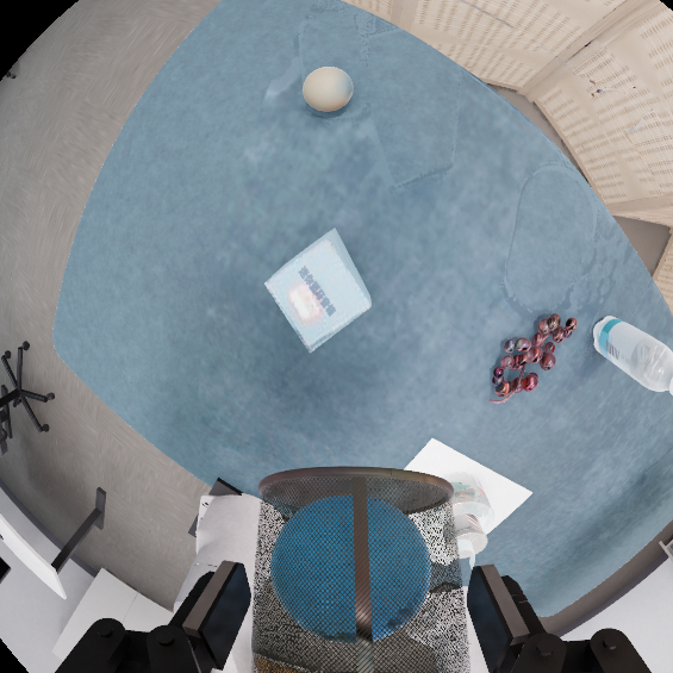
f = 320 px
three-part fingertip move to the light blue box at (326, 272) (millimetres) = left: 32; up: 146; forward: 181
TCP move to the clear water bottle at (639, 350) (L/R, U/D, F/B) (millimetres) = right: 304; up: 81; forward: 174
